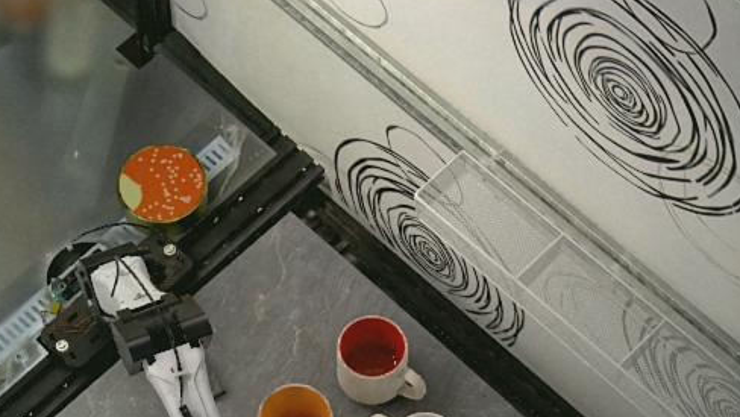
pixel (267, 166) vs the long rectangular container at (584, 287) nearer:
long rectangular container at (584, 287)
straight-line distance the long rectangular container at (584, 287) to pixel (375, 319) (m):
0.36
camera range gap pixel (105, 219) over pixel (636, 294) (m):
0.48
